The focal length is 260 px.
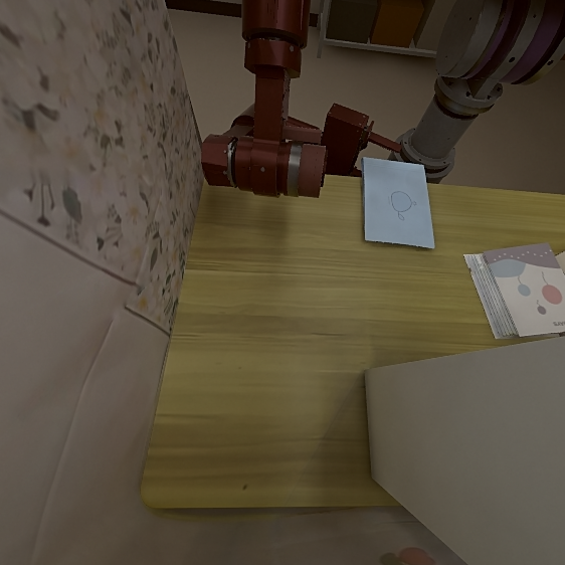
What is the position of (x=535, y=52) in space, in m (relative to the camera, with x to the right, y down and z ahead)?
(0.407, -0.370, 0.389)

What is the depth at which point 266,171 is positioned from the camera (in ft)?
1.050

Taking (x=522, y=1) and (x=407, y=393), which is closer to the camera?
(x=407, y=393)

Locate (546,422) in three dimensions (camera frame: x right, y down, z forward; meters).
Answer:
(0.150, 0.079, 0.142)

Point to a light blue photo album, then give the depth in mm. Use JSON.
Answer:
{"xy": [388, 214], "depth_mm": 533}

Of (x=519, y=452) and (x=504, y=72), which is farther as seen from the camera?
(x=504, y=72)

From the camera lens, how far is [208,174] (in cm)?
34.5

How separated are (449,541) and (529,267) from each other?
0.499m

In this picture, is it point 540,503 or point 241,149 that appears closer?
point 540,503

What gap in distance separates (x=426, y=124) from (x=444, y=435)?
0.615m

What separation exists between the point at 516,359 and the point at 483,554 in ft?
0.471

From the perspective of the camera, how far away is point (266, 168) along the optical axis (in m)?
0.318

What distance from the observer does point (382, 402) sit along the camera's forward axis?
0.360 meters

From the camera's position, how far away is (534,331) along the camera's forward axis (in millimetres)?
445

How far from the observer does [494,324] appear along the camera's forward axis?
1.554 feet

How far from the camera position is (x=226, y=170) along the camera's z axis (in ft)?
1.096

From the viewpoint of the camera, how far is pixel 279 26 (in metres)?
0.257

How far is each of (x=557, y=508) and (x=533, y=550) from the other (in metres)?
0.036
